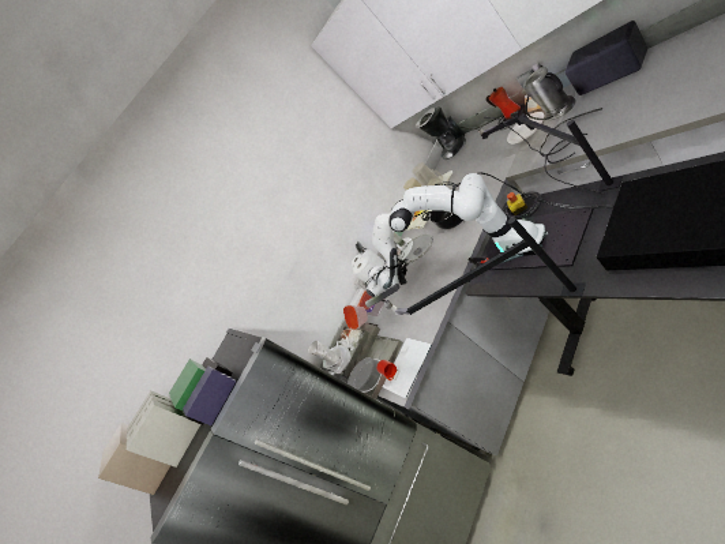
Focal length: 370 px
[INFO] the cabinet door located at (428, 22) rearward offset from the spot at (660, 210): 2.2 feet
[INFO] distance from the cabinet door located at (428, 22) to the grey base cabinet located at (464, 389): 6.4 feet
[INFO] depth of the grey base cabinet located at (464, 389): 6.8 feet
[INFO] closest between the spot at (656, 212) and the spot at (222, 132): The spot at (656, 212)
[INFO] the spot at (371, 529) depth value: 5.6 feet
[INFO] depth of the spot at (600, 524): 5.7 feet
[INFO] sensor-to-spot at (325, 325) distance: 8.0 feet
